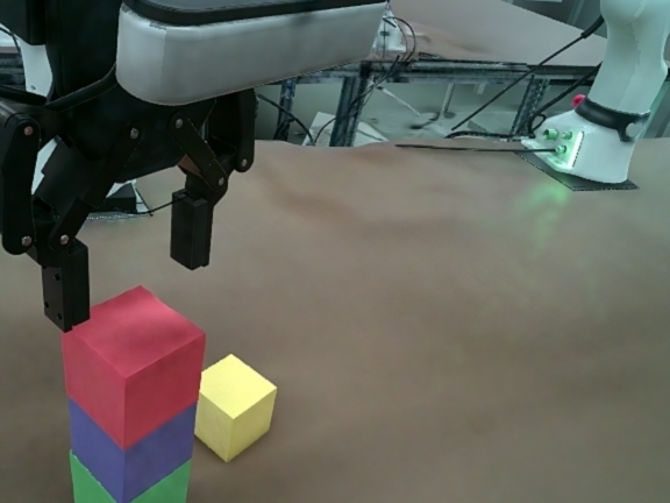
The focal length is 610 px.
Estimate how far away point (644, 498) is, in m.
0.585
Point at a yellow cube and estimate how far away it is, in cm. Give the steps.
Location: (243, 396)
Opposite edges: (201, 438), (259, 373)
Apparent span = sqrt((259 - 201)^2 + (438 - 373)^2) = 87 px
Actual span: about 8.2 cm
Distance from the camera = focal length * actual span / apparent span = 610 * 8.2 / 87 = 57.5 cm
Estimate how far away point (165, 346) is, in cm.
34.5
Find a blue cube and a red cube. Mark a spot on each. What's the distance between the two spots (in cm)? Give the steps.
Blue cube: pixel (156, 446), depth: about 38.0 cm
Red cube: pixel (102, 355), depth: about 33.3 cm
Gap across the image: about 6.8 cm
Depth gap = 38.0 - 33.3 = 4.7 cm
Straight-line distance = sqrt(gap across the image^2 + depth gap^2) = sqrt(6.8^2 + 4.7^2) = 8.3 cm
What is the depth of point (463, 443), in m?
0.617
